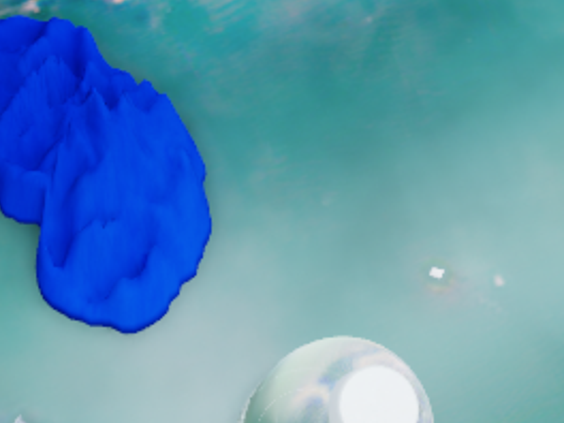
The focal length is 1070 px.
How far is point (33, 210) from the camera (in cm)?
62.4
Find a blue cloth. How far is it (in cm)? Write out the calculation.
Pixel: (107, 210)
Endpoints: (18, 14), (164, 314)
Apparent size = sqrt((164 - 18)^2 + (314 - 14)^2) = 334 px
Physical size: about 20.7 cm
Distance from the camera = focal length * physical size / apparent size = 1070 * 20.7 / 334 = 66.3 cm
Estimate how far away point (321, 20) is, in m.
0.699
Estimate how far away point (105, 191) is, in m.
0.612
